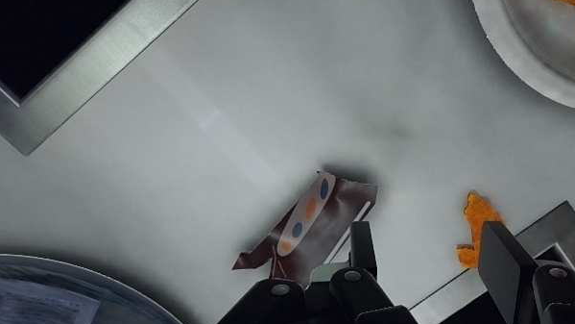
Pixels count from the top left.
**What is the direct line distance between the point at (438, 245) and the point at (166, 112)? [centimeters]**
14.6 centimeters

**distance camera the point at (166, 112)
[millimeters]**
227 millimeters

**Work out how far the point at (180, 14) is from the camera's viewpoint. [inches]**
8.4 inches

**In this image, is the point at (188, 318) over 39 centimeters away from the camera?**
no

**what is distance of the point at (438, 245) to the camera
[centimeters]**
23.3 centimeters

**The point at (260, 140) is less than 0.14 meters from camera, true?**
no

